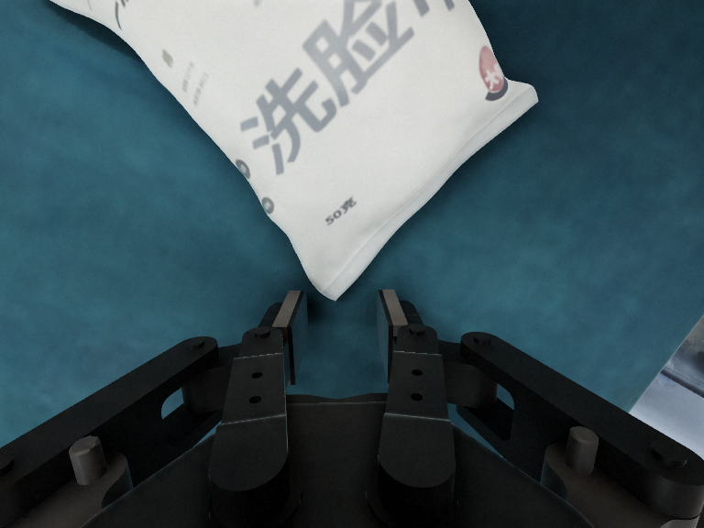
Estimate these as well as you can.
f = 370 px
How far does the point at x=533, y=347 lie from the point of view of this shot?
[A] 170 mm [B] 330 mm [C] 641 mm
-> [A]
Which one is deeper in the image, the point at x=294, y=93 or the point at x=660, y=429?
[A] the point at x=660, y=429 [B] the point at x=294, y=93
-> [A]
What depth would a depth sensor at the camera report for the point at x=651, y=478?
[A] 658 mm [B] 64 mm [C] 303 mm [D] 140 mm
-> [B]
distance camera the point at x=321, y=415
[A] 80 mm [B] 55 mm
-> [A]
